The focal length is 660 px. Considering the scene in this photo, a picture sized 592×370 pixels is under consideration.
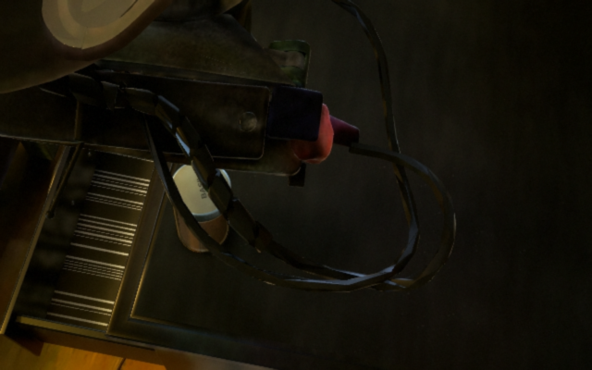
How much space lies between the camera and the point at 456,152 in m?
0.619

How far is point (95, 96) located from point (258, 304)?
33.1 cm

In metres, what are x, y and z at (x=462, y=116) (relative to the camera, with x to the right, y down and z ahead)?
(0.159, -0.066, 0.635)

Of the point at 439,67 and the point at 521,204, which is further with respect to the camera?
the point at 439,67

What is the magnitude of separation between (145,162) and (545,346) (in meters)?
0.876

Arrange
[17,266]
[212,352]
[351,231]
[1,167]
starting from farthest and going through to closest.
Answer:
[17,266] → [1,167] → [351,231] → [212,352]

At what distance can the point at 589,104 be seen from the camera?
25.79 inches

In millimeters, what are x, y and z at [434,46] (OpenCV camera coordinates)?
(139, -139, 665)

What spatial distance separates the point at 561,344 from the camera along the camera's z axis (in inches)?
21.82

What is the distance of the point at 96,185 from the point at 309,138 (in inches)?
40.87

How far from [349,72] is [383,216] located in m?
0.151

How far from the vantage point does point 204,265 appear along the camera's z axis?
55.2 cm

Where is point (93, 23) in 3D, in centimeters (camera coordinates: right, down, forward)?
(-5.1, -4.1, 16.7)

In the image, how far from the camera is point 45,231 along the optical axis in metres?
1.039

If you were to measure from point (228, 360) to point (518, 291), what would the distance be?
25.3 cm

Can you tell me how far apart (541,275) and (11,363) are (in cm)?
143.6

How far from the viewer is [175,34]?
267 millimetres

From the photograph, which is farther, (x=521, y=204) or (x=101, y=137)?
(x=521, y=204)

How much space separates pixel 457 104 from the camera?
0.640 m

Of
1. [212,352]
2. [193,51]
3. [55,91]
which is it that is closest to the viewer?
[55,91]

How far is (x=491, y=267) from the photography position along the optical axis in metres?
0.576

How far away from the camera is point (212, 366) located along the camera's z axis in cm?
75.0

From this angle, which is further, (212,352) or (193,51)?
(212,352)
